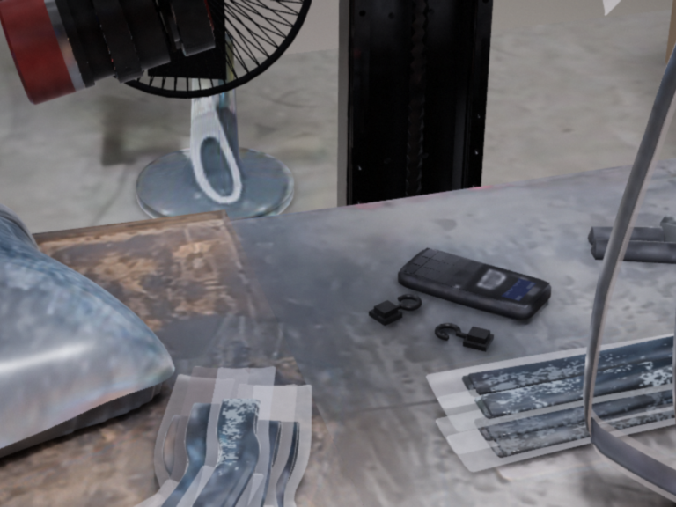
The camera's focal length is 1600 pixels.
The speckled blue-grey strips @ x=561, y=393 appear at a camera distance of 1111 mm.
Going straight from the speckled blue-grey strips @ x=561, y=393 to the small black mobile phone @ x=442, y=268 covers 177 mm.
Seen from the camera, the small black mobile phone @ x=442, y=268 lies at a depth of 1246 mm.
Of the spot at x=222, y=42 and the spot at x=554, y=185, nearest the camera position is the spot at x=554, y=185.
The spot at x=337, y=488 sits 1045 mm from the camera.
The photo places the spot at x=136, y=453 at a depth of 1072 mm.
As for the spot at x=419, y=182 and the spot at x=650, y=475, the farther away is the spot at x=419, y=182.
